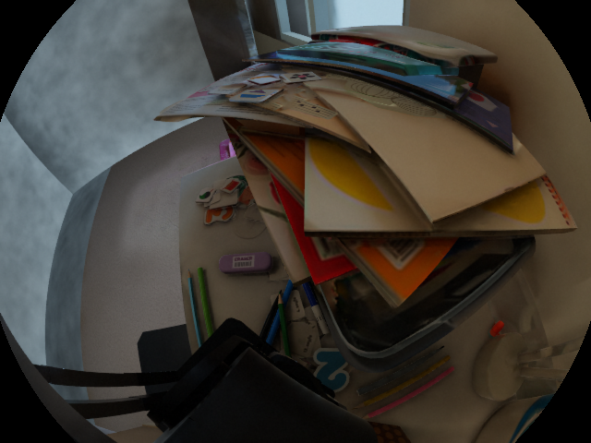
estimated depth of the purple book @ (489, 124): 11cm.
the white stand @ (500, 350) distance from viewpoint: 16cm.
the light blue pencil @ (196, 326) to the orange book @ (377, 258) depth separation: 17cm.
distance camera to the point at (268, 267): 29cm.
the point at (289, 253)-the point at (128, 380) closer to camera: The point at (289, 253).
depth at the point at (322, 145): 13cm.
sensor-to-point at (187, 114) distance: 17cm.
